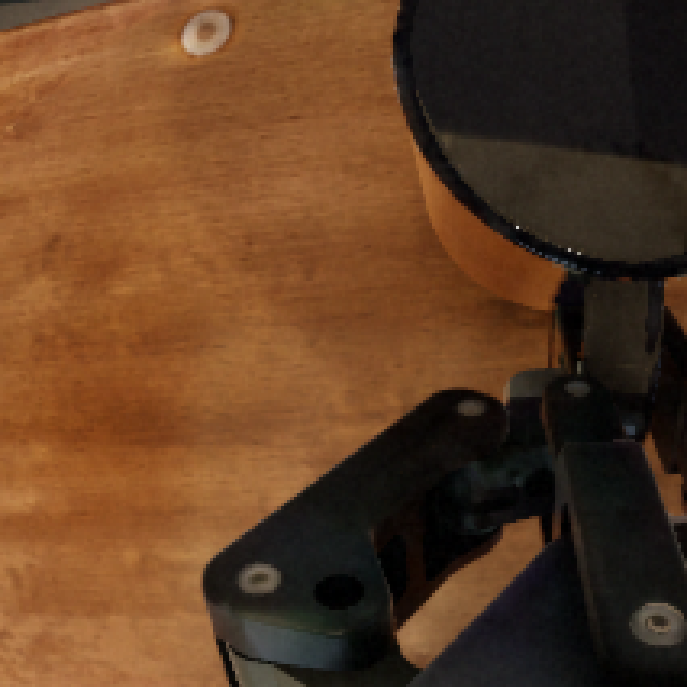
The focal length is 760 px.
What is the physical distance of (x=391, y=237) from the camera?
9.43 inches

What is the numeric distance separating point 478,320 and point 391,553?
13.3 centimetres

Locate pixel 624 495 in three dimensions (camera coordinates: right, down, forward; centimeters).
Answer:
(3.5, 1.9, 8.8)

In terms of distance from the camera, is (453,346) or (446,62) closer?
(446,62)

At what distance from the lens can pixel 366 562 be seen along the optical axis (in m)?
0.088

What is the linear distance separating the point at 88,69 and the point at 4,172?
0.165 feet

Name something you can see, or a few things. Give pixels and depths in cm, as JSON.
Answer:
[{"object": "black mug", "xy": [656, 88], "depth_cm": 11.5}]

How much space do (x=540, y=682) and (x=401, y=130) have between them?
203 millimetres

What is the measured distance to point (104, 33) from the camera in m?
0.272

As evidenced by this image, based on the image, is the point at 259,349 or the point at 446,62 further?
the point at 259,349

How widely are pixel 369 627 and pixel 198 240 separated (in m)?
0.191

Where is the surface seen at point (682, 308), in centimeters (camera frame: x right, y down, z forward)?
(10.6, -1.2, 22.0)

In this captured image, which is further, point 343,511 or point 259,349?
point 259,349

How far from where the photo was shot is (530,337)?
0.227 meters

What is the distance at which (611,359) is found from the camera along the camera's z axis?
12.5 cm

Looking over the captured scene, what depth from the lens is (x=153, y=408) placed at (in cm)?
24.7

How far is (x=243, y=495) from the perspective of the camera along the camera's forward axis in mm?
237

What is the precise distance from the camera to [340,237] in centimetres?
24.3
